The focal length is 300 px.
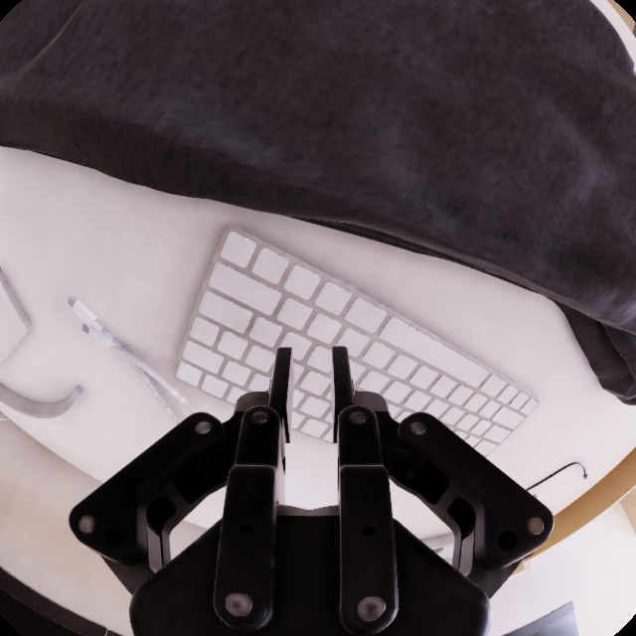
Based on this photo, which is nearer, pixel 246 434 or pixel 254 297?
pixel 246 434

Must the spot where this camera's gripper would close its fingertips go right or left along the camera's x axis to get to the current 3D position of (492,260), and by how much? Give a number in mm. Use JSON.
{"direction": "right", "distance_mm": 68}

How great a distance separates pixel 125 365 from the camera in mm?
198

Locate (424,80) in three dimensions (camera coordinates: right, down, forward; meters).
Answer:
(0.040, -0.088, 0.082)

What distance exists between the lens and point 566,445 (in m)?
0.25

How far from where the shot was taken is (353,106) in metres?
0.09

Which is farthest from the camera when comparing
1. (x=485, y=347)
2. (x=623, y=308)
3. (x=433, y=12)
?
(x=485, y=347)

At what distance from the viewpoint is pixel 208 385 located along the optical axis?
0.614 feet

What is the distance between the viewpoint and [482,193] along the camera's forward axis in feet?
0.33

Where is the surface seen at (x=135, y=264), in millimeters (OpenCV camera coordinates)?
(-113, -33, 160)

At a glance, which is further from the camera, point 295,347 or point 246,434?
point 295,347

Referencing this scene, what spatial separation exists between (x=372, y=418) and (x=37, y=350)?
30.8 cm

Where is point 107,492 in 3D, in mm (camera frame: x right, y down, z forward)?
(-58, 48, 58)

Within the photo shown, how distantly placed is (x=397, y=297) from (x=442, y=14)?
14.8 cm

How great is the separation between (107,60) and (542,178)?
0.657ft

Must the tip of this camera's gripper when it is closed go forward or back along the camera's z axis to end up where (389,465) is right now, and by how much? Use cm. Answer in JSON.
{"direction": "back", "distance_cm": 4.7}

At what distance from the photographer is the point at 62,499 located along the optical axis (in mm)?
269

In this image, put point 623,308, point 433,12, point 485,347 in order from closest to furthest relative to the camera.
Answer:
point 433,12 < point 623,308 < point 485,347

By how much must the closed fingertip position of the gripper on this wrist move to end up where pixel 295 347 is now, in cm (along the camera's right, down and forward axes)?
(-1.1, -0.3, 4.1)

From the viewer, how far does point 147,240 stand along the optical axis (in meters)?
0.15

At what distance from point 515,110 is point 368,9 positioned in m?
0.07

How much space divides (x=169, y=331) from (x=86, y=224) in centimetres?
9.3

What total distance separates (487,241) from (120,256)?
0.647 ft

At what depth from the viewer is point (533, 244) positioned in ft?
0.35

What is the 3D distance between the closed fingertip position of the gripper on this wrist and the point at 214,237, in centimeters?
8.6

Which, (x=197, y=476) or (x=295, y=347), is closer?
(x=197, y=476)

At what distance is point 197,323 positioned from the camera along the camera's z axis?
167mm
